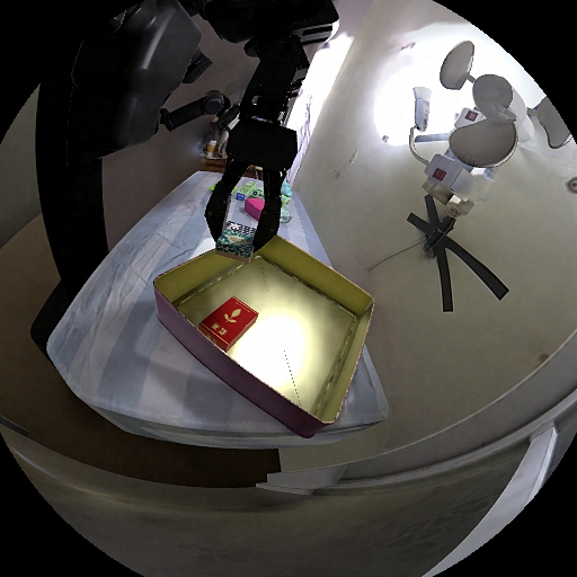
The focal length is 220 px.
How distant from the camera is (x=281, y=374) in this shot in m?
0.309

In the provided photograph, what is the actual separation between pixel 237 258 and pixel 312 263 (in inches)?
8.24

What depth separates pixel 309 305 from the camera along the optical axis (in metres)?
0.445

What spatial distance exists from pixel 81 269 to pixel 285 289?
668mm

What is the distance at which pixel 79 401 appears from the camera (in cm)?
56.4

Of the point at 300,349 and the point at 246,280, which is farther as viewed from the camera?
the point at 246,280

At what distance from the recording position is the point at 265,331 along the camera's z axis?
361 millimetres

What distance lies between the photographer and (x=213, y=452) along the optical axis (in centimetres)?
68.6

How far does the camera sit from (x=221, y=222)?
11.34 inches

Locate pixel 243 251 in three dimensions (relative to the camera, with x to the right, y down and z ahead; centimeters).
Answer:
(-6.1, -5.1, 30.0)

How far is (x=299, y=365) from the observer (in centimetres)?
33.1

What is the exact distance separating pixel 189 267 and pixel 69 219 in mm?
484

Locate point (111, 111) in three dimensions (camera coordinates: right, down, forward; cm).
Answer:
(-35.9, -35.9, 24.0)

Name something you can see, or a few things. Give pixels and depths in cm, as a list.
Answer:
- biscuit tin (285, 336): 36.7 cm
- tissue pack (242, 236): 32.1 cm

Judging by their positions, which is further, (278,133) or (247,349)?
(247,349)

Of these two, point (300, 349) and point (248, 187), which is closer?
point (300, 349)

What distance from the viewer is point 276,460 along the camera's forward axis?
29.14 inches

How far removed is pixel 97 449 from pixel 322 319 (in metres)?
1.005
